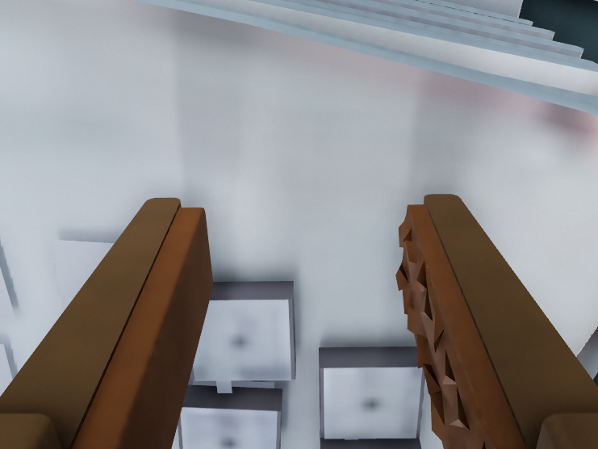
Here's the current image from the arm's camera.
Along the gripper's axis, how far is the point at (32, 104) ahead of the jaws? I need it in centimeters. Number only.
1.2

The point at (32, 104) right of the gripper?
no

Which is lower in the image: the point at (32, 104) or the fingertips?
the fingertips

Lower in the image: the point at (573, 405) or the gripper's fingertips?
the point at (573, 405)

